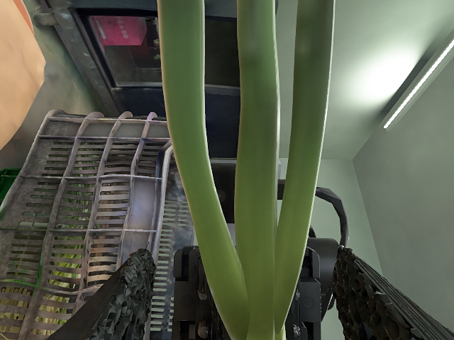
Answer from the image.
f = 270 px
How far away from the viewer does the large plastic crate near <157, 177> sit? 52.3 cm
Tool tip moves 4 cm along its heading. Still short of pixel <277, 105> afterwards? no
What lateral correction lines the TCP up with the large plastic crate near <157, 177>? 14.2 cm to the left
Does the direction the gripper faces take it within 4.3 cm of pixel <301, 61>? no
